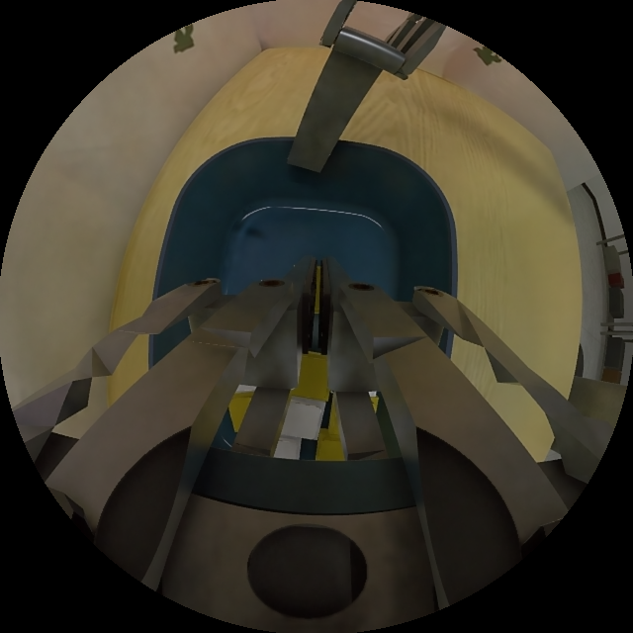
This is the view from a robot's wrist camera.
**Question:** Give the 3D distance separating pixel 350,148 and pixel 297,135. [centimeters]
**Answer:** 3

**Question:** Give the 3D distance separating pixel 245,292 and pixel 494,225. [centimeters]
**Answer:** 24

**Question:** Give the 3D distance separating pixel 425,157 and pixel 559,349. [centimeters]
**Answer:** 29

